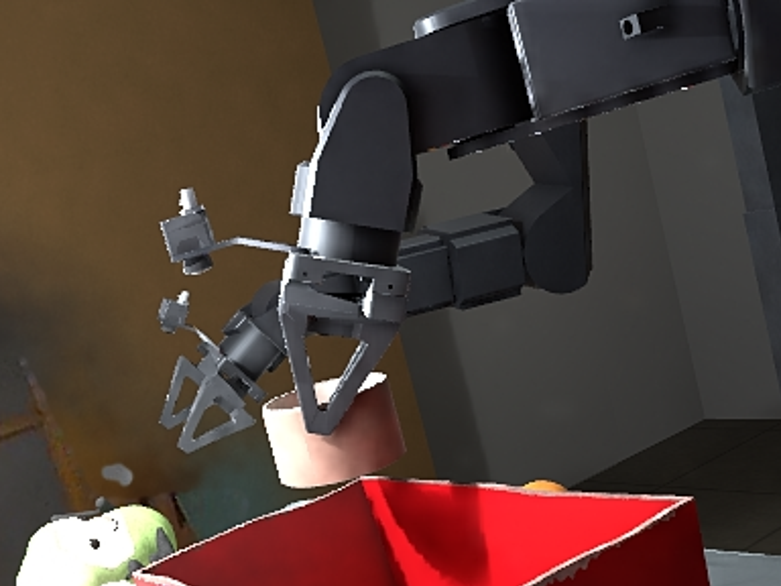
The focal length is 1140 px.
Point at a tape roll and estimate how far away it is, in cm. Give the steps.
Position in the image: (354, 456)
Endpoints: (272, 448), (396, 416)
Apparent span = √((396 − 272)² + (448 − 416)²) = 128 px
Physical span ≈ 7.6 cm
Distance from the camera = focal length × physical span / apparent span = 1140 × 7.6 / 128 = 67.7 cm
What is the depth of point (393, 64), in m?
0.601
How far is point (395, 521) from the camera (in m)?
0.754
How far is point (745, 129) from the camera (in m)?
1.110
